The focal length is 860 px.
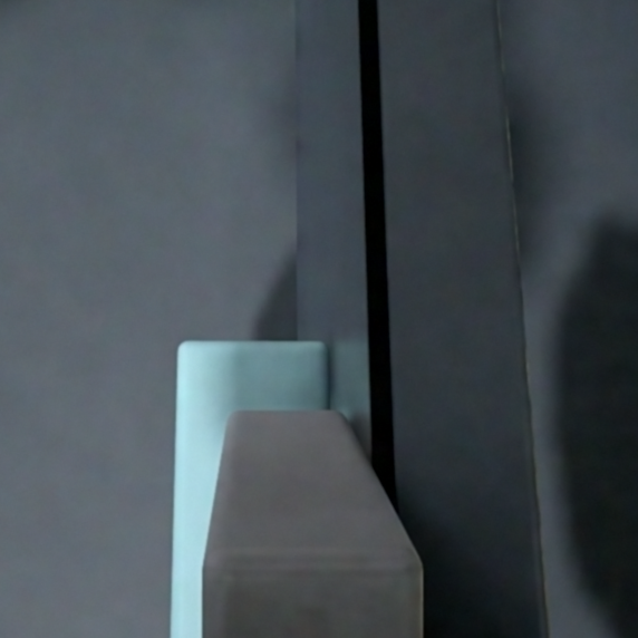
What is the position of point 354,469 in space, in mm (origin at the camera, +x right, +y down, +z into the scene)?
(7, 31, 187)

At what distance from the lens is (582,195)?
24.00 inches

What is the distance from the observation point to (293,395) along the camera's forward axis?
309 millimetres

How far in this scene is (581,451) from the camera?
1.877 ft

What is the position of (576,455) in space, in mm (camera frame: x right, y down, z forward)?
(163, 86, 571)

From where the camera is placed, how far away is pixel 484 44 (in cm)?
20.1

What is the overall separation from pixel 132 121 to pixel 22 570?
1.001 feet

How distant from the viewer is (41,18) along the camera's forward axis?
0.610 metres

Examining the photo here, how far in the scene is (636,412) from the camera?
0.580 metres

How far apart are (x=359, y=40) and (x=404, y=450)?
0.353 feet

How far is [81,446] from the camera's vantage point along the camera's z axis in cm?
54.9

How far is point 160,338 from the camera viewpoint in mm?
567

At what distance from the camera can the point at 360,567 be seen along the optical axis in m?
0.137

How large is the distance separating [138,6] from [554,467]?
43.3 cm

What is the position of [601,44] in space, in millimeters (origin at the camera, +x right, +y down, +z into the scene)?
(207, -203, 636)
